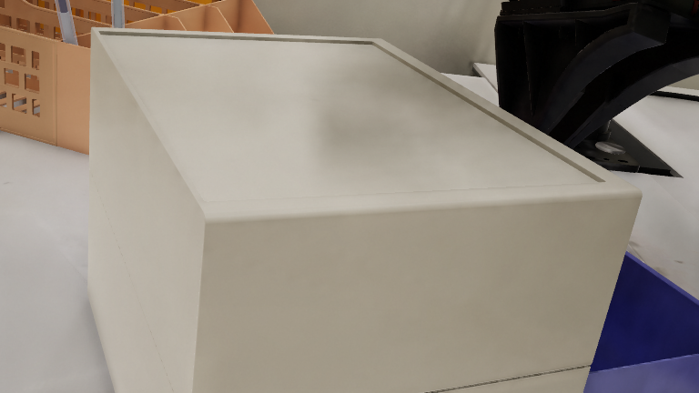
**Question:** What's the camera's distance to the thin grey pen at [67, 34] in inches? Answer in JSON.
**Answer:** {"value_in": 25.9}

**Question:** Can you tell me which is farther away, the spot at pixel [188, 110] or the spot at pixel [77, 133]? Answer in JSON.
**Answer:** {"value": "spot at pixel [77, 133]"}

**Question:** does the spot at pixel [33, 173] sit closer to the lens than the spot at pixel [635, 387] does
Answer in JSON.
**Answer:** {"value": false}

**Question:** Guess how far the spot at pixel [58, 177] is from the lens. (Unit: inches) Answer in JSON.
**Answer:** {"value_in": 25.2}

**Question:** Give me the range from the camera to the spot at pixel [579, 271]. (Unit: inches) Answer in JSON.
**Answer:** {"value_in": 12.3}

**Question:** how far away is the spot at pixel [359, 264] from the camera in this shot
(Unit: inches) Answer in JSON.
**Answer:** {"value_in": 10.6}

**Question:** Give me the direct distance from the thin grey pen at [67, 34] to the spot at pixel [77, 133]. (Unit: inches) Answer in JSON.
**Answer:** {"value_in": 3.2}

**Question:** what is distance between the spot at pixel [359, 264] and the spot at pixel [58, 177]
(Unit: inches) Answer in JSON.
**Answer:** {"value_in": 17.3}

